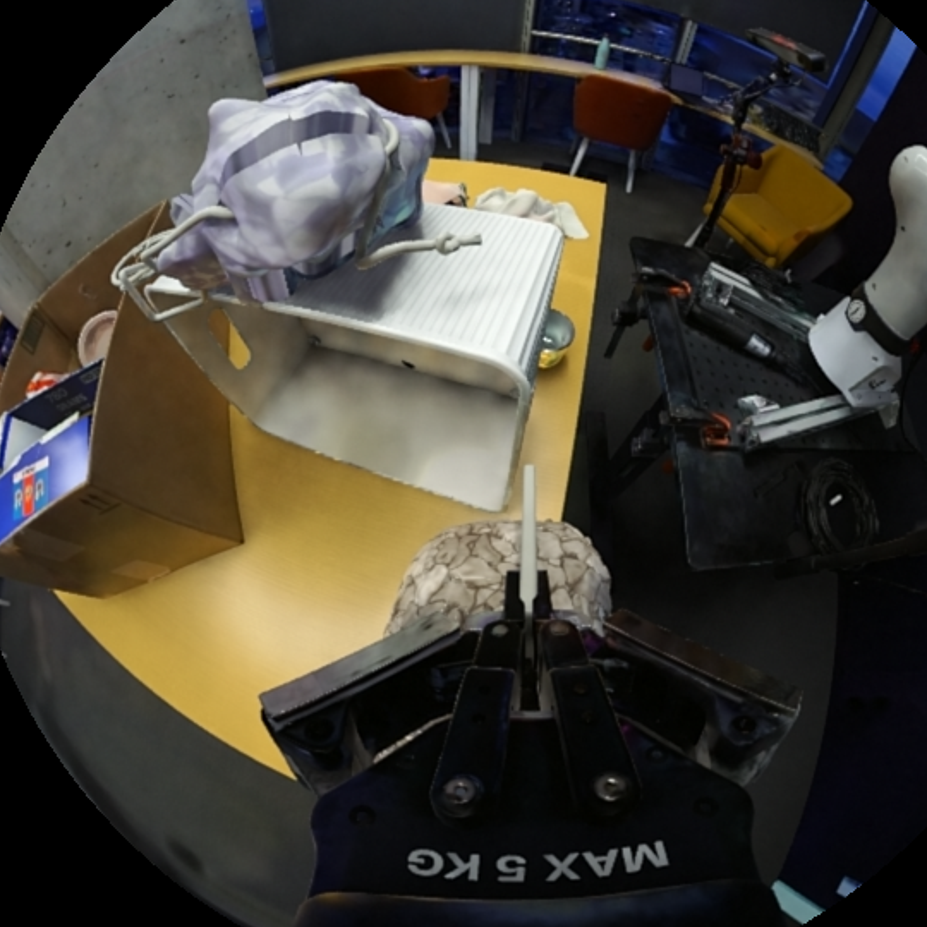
Image up/down needed from the gripper axis for the white cord at (126,282): up
the white cord at (126,282) forward distance from tips along the gripper's axis: 29 mm
TCP lateral offset to the white cord at (126,282): left: 280 mm
